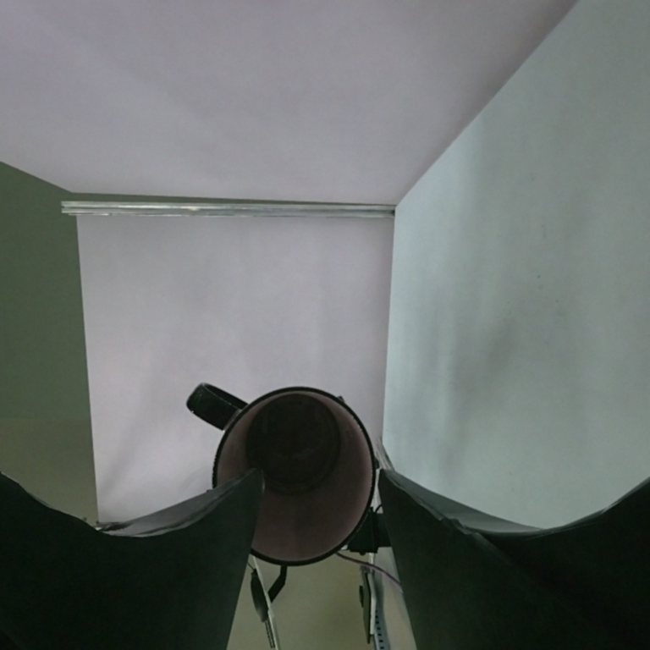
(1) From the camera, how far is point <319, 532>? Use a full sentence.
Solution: Measured from the camera, point <319, 532> is 15.8 cm away.
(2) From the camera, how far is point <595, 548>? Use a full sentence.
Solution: Measured from the camera, point <595, 548> is 2.9 cm away.
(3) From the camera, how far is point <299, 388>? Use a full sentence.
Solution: Measured from the camera, point <299, 388> is 15.6 cm away.
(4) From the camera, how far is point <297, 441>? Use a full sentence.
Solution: Measured from the camera, point <297, 441> is 22.3 cm away.
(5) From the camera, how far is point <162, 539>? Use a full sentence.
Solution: Measured from the camera, point <162, 539> is 4.9 cm away.
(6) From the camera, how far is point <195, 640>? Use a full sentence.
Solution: Measured from the camera, point <195, 640> is 6.1 cm away.
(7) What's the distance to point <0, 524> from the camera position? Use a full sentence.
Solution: From the lens, point <0, 524> is about 2.4 cm away.
